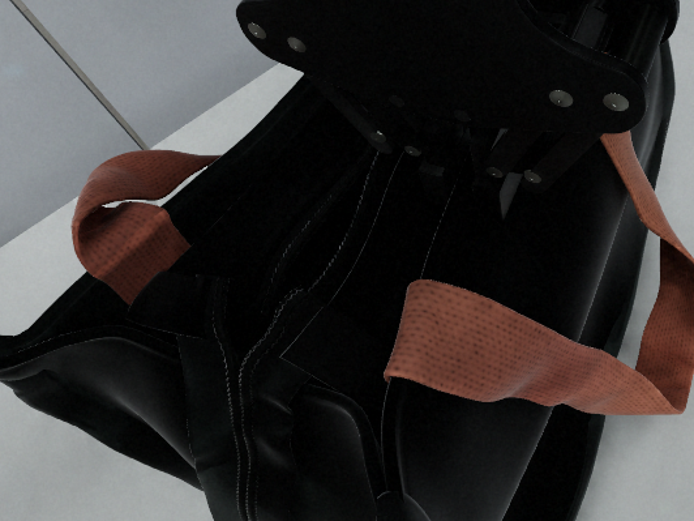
### Is point 432,106 set back farther from the camera than point 150,341? (yes/no)
No.

### Is point 455,140 nearer to the camera than point 692,468, or the other way round?
point 455,140

### Report the point-to-point distance between point 150,341 and point 432,106. Measure in centimetres. Just the number.
10.0

### closer to camera: point 471,408 or point 368,148?
point 471,408

### Quick one: depth of point 578,291, in centimetres? Just the number.
21.2

### Distance from point 368,148 to point 692,468, in centimetres? Just the number.
21.5

